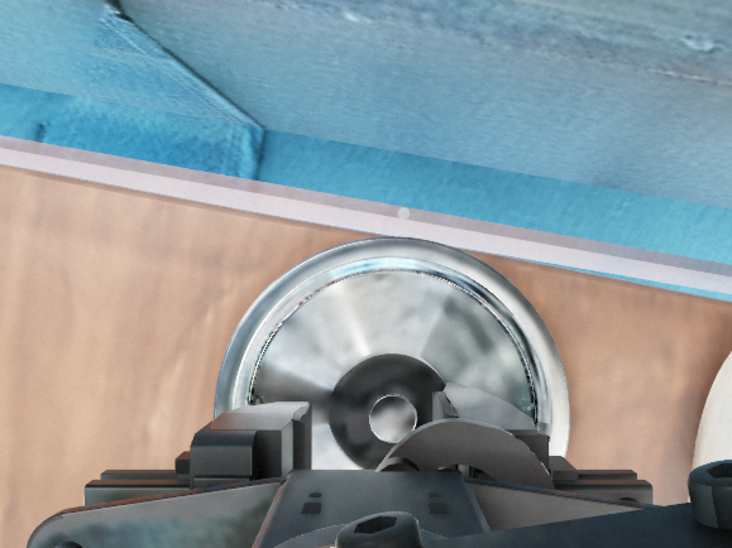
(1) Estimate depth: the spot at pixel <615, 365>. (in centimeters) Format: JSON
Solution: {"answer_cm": 19.0}
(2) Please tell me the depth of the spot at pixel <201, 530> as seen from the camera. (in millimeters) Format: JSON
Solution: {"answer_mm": 100}
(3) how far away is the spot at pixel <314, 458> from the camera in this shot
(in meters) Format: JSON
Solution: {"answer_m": 0.187}
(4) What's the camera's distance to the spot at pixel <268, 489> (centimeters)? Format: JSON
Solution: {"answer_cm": 10.0}
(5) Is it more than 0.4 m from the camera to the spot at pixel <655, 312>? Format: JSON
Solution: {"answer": false}
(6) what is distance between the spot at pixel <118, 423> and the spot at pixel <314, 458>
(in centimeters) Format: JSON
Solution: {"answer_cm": 5.6}
